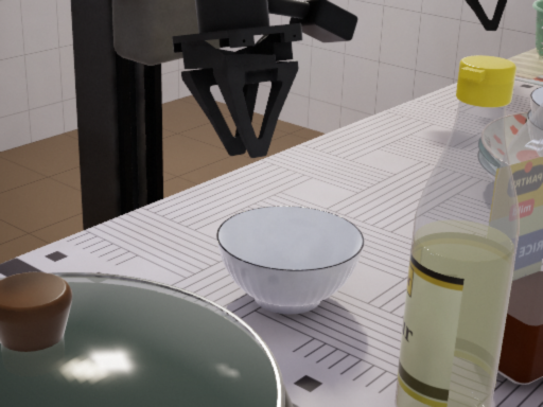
[INFO] depth order the clear bottle at pixel (x=442, y=335) vs the surface at (x=343, y=318) - farther: The surface at (x=343, y=318).
[INFO] farther object (the surface at (x=150, y=98) | the white bowl at pixel (x=294, y=264)): The surface at (x=150, y=98).
[INFO] distance from camera to the surface at (x=59, y=335): 0.442 m.
